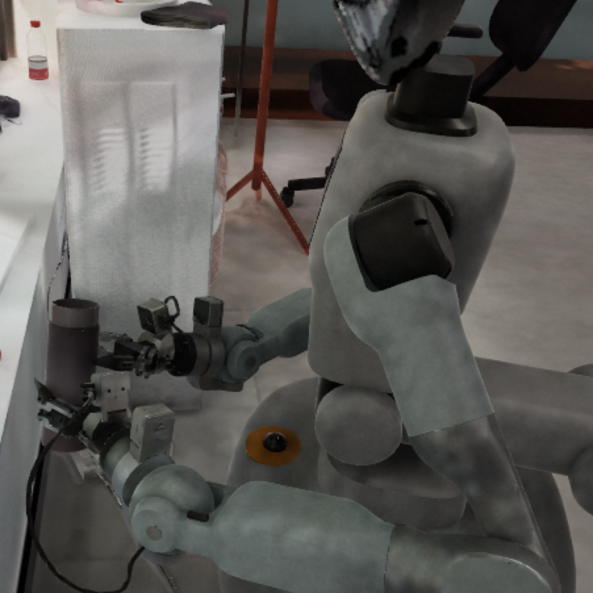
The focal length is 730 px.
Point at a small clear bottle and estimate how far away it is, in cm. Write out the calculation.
Location: (33, 47)
Opposite edges: (35, 19), (39, 85)
Apparent size = sqrt((39 - 35)**2 + (85 - 19)**2) = 66 px
True size ~ 20.1 cm
Distance = focal length * true size / apparent size = 730 * 20.1 / 66 = 222.3 cm
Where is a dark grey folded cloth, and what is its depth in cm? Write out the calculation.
Location: (205, 19)
Opposite edges: (143, 11), (228, 18)
Apparent size = sqrt((228 - 143)**2 + (18 - 11)**2) = 85 px
True size ~ 14.5 cm
Distance = focal length * true size / apparent size = 730 * 14.5 / 85 = 124.5 cm
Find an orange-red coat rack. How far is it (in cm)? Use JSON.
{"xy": [255, 176], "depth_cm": 233.8}
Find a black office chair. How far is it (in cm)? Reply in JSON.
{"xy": [520, 42], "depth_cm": 215.5}
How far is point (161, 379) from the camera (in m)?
1.619
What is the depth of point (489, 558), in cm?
66.0
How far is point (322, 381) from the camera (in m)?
1.097
